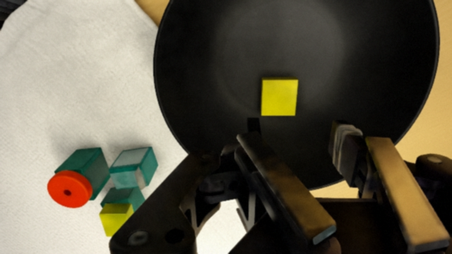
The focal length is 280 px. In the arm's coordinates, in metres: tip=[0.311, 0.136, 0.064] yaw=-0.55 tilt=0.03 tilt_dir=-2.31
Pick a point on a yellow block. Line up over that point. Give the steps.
Yellow block: at (286, 93)
Spot straight below the gripper: (280, 94)
Gap right in the picture ≈ 0.005 m
Gap up in the picture ≈ 0.001 m
Picture right, in the arm's axes = (cos(yaw), sin(yaw)) = (cos(-0.55), sin(-0.55)) = (0.853, -0.523)
Picture up, in the arm's axes = (-sin(yaw), cos(yaw)) = (0.523, 0.853)
Move = gap right × picture right + gap up × picture up = 0.005 × (0.853, -0.523) + 0.001 × (0.523, 0.853) = (0.005, -0.002) m
Goal = tip + move = (0.311, 0.136) + (0.005, -0.002) = (0.316, 0.134) m
Length of the move = √(0.005² + (-0.002)²) = 0.005 m
Lined up before moving (within 0.02 m)? 0.005 < 0.02, so yes
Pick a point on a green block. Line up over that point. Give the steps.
Green block: at (95, 171)
Spot straight below the gripper: (280, 94)
Gap right in the picture ≈ -0.167 m
Gap up in the picture ≈ -0.073 m
Picture right, in the arm's axes = (cos(yaw), sin(yaw)) = (cos(-0.55), sin(-0.55)) = (0.853, -0.523)
Picture up, in the arm's axes = (-sin(yaw), cos(yaw)) = (0.523, 0.853)
Move = gap right × picture right + gap up × picture up = -0.167 × (0.853, -0.523) + (-0.073) × (0.523, 0.853) = (-0.181, 0.025) m
Goal = tip + move = (0.311, 0.136) + (-0.181, 0.025) = (0.130, 0.161) m
Length of the move = √((-0.181)² + 0.025²) = 0.183 m
Lined up before moving (within 0.02 m)? 0.183 ≥ 0.02, so no
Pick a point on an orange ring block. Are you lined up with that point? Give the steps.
Orange ring block: at (63, 193)
Spot straight below the gripper: (280, 94)
Gap right in the picture ≈ -0.185 m
Gap up in the picture ≈ -0.079 m
Picture right, in the arm's axes = (cos(yaw), sin(yaw)) = (cos(-0.55), sin(-0.55)) = (0.853, -0.523)
Picture up, in the arm's axes = (-sin(yaw), cos(yaw)) = (0.523, 0.853)
Move = gap right × picture right + gap up × picture up = -0.185 × (0.853, -0.523) + (-0.079) × (0.523, 0.853) = (-0.199, 0.029) m
Goal = tip + move = (0.311, 0.136) + (-0.199, 0.029) = (0.112, 0.165) m
Length of the move = √((-0.199)² + 0.029²) = 0.201 m
Lined up (within 0.02 m)? 0.201 ≥ 0.02, so no
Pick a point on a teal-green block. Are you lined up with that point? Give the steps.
Teal-green block: at (131, 174)
Spot straight below the gripper: (280, 94)
Gap right in the picture ≈ -0.127 m
Gap up in the picture ≈ -0.068 m
Picture right, in the arm's axes = (cos(yaw), sin(yaw)) = (cos(-0.55), sin(-0.55)) = (0.853, -0.523)
Picture up, in the arm's axes = (-sin(yaw), cos(yaw)) = (0.523, 0.853)
Move = gap right × picture right + gap up × picture up = -0.127 × (0.853, -0.523) + (-0.068) × (0.523, 0.853) = (-0.144, 0.008) m
Goal = tip + move = (0.311, 0.136) + (-0.144, 0.008) = (0.167, 0.144) m
Length of the move = √((-0.144)² + 0.008²) = 0.144 m
Lined up (within 0.02 m)? 0.144 ≥ 0.02, so no
